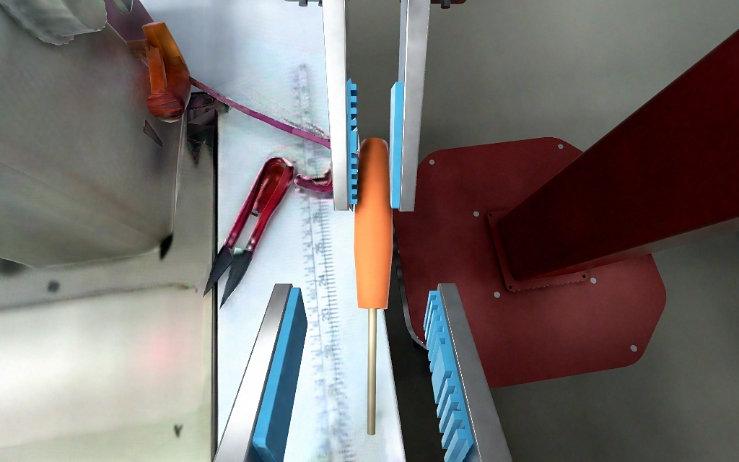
(1) Which object has the greater depth, the orange lever located at (162,47) or the orange screwdriver located at (372,214)?
Solution: orange lever
(2) What is the distance between the camera and the red thread snips located at (282,177) (mm)?
Solution: 255
(3) ok so the purple cord located at (213,92) and the point at (80,102), which one is further away from the camera in this shot
Solution: purple cord located at (213,92)
(4) I'd like to know the distance between the orange lever located at (162,47) and the red thread snips located at (282,177). Report lengths in mm.
Solution: 120
(5) How far into the scene is the point at (698,29), counting from the camera (mm)?
Solution: 1275
